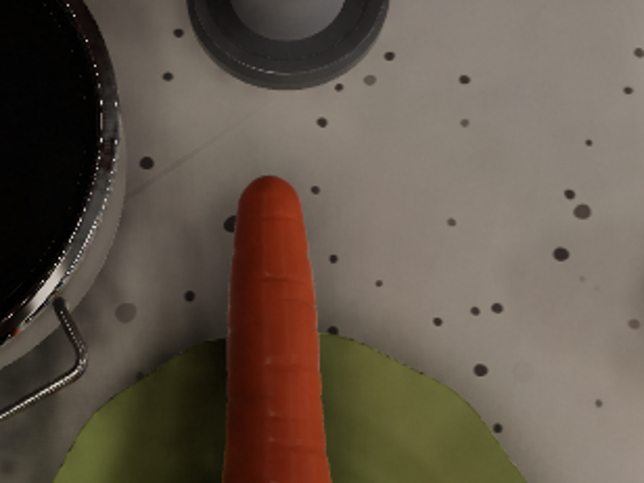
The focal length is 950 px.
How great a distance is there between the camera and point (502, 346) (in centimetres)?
19.9

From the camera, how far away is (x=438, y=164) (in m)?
0.21

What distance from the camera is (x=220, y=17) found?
20.7 cm

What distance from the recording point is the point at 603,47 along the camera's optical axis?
215 millimetres

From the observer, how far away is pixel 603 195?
20.7 cm

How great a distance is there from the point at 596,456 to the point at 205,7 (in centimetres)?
12.3

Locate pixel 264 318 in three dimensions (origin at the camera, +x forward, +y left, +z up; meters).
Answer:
(0.168, 0.010, -0.014)

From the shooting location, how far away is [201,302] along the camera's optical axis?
197mm

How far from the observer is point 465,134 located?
0.685 ft

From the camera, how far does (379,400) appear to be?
0.606ft

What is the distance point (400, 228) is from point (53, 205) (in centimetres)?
7.4

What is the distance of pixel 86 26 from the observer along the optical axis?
0.17 m

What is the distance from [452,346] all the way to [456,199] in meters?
0.03

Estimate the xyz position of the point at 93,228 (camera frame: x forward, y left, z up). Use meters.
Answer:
(0.165, 0.041, 0.002)

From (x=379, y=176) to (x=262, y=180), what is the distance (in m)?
0.04

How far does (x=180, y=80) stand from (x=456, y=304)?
7.7 centimetres

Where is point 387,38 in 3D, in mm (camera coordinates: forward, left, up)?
(213, -14, 45)

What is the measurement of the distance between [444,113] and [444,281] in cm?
3.7
